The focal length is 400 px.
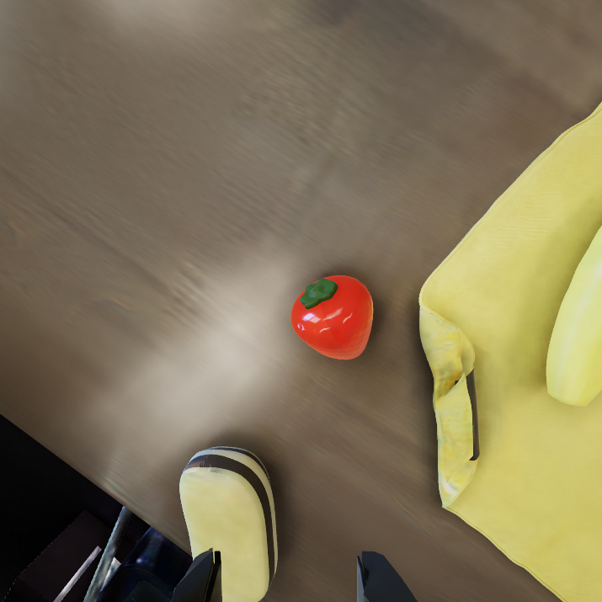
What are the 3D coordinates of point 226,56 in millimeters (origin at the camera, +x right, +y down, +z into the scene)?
(-38, -124, 205)

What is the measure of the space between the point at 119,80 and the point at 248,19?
0.252 ft

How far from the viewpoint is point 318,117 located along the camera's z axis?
0.202m

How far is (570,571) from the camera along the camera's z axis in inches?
8.75

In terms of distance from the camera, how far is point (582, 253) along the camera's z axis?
19.2cm

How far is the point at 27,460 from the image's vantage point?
31.6 cm

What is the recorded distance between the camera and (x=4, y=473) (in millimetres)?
322

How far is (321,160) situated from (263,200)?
0.121 feet

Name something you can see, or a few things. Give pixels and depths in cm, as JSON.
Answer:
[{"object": "red toy strawberry", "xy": [326, 309], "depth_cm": 18.2}]

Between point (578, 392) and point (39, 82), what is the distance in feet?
1.047

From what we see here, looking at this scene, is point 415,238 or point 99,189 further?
point 99,189

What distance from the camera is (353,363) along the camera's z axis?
22.3cm

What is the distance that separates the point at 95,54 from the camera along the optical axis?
0.216 m

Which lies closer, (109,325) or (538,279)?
(538,279)

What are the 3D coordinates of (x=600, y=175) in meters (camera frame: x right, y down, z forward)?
(0.137, -0.057, 0.185)

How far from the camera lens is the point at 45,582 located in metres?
0.260

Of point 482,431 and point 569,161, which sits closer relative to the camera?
point 569,161
